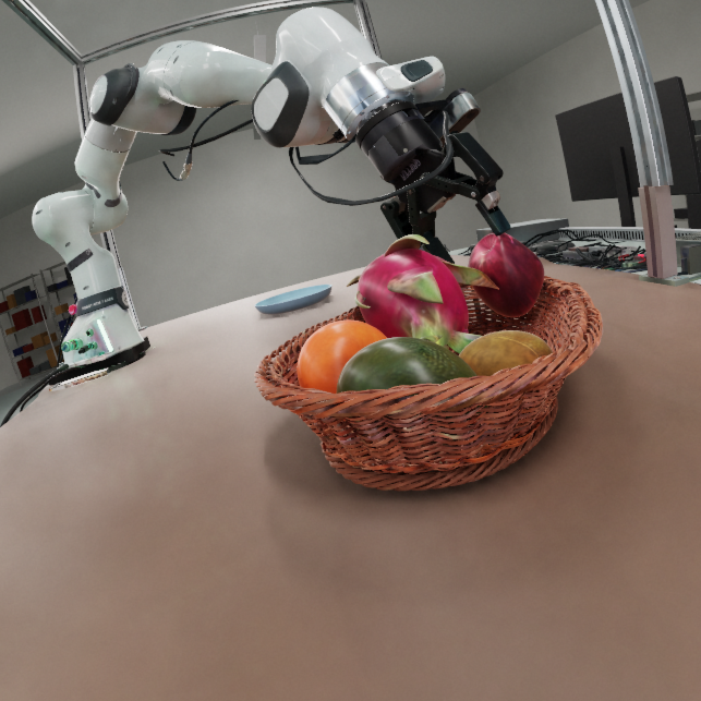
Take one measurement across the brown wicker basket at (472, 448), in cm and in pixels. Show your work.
Actual size ≈ 16.2 cm
Opposite edges: (303, 420), (593, 352)
Apparent size = √((593 - 303)² + (420 - 352)²) = 298 px
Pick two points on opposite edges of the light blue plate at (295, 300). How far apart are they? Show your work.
Actual size ≈ 18.2 cm
Opposite edges: (257, 310), (331, 290)
Apparent size = √((331 - 257)² + (310 - 290)²) = 77 px
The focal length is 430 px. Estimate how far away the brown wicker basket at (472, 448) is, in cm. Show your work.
Depth = focal length · actual size / apparent size = 430 · 16.2 / 298 = 23.4 cm
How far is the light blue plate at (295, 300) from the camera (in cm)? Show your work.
Depth = focal length · actual size / apparent size = 430 · 18.2 / 77 = 101.6 cm
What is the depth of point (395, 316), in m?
0.364
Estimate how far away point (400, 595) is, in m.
0.172
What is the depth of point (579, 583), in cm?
15.1
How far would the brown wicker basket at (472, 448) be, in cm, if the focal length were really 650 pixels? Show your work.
Depth = focal length · actual size / apparent size = 650 · 16.2 / 298 = 35.3 cm
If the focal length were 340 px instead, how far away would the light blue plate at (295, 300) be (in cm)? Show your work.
Depth = focal length · actual size / apparent size = 340 · 18.2 / 77 = 80.4 cm
